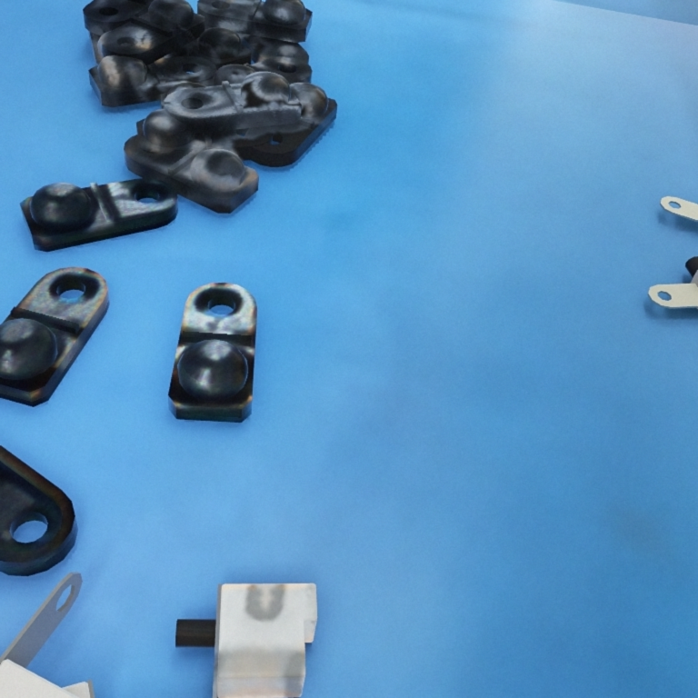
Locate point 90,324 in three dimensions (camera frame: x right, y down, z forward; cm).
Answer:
(-6.5, -0.6, 20.7)

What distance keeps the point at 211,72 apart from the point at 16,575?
19.7cm

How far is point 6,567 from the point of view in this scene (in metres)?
0.159

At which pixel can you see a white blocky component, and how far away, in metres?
(272, 655), 0.148 metres

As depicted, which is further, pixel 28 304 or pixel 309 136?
pixel 309 136

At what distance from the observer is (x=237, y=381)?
193mm

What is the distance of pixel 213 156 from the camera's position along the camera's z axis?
24.8 centimetres

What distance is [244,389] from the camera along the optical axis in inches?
7.73

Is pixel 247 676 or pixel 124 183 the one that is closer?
pixel 247 676

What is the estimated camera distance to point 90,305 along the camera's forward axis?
8.27 inches

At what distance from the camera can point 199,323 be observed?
0.689 ft

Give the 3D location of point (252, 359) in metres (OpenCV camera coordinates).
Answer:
(-0.024, 0.003, 0.203)

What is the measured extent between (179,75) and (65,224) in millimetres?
90

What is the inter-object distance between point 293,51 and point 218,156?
0.091m

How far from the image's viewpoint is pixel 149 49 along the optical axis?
28.6cm

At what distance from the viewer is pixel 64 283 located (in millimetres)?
215

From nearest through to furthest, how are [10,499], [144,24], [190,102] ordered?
[10,499]
[190,102]
[144,24]

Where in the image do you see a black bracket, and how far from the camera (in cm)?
[74, 219], 22.9 cm

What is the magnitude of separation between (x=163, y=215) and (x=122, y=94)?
0.066m
